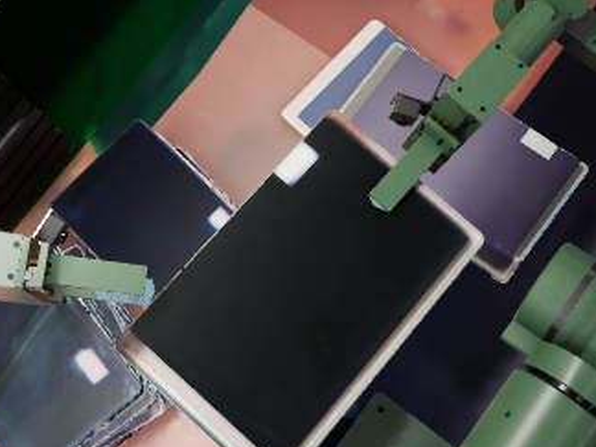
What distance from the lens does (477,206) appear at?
1.30 metres

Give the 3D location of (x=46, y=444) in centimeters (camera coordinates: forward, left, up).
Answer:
(119.8, 28.6, -25.0)

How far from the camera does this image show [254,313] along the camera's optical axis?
0.90 metres

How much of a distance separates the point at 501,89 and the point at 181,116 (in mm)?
585

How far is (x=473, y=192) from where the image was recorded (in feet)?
4.29

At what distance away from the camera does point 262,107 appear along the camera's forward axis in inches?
54.46

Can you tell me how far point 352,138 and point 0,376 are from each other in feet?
1.78

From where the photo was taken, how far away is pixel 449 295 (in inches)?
78.22

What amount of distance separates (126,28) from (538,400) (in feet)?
2.75

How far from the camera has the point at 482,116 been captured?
0.90 metres

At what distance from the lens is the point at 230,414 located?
2.880 feet

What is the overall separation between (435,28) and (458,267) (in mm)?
539

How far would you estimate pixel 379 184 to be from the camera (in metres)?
0.94

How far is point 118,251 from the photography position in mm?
1247

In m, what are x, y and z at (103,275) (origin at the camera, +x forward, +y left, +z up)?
(0.850, 0.158, -0.042)

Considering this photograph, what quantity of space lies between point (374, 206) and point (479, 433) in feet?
0.69

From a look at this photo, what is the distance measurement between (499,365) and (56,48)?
100.3cm

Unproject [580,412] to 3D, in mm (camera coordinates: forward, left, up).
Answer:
(845, -220, -147)
